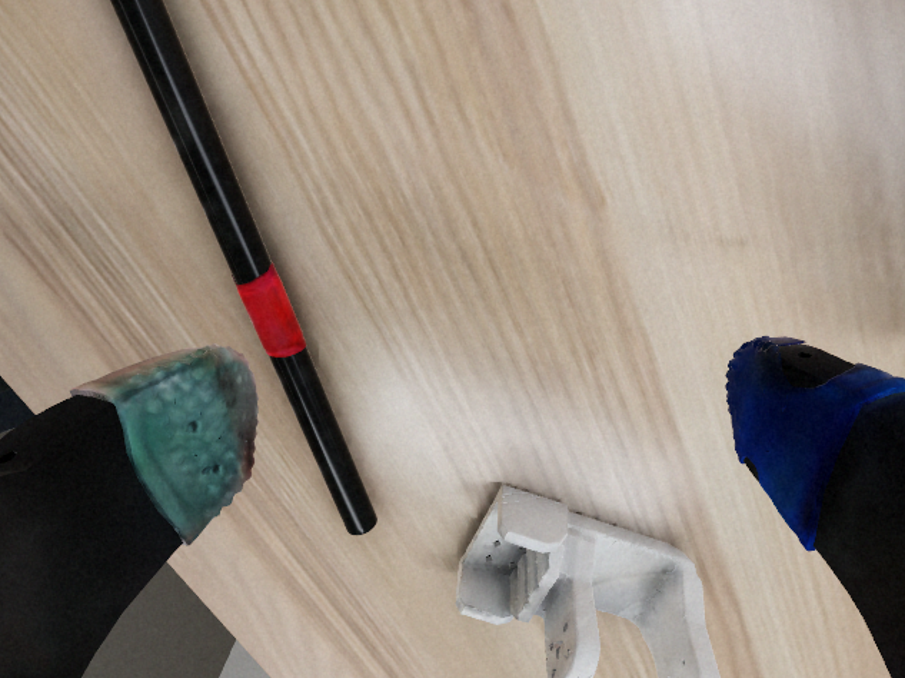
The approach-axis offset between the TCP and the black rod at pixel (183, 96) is 78 mm.
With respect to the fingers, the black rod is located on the left.
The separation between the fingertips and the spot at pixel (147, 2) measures 127 mm.
